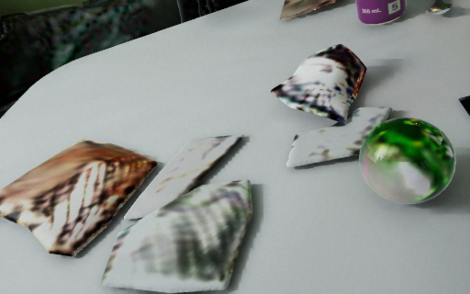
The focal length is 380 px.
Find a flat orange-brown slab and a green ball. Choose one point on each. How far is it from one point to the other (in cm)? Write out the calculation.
Flat orange-brown slab: pixel (90, 180), depth ≈ 43.1 cm
Green ball: pixel (407, 149), depth ≈ 25.4 cm
Offset in the image plane ≈ 28.3 cm
Depth offset = 43.1 - 25.4 = 17.7 cm
Straight-line distance = sqrt(offset in the image plane^2 + depth offset^2) = sqrt(28.3^2 + 17.7^2) = 33.4 cm
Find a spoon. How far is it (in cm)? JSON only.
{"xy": [443, 8], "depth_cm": 50.6}
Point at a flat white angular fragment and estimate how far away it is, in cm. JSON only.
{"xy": [197, 235], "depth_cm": 31.9}
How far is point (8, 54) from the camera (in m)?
1.351
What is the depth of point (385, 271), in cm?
25.2
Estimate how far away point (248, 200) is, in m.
0.336
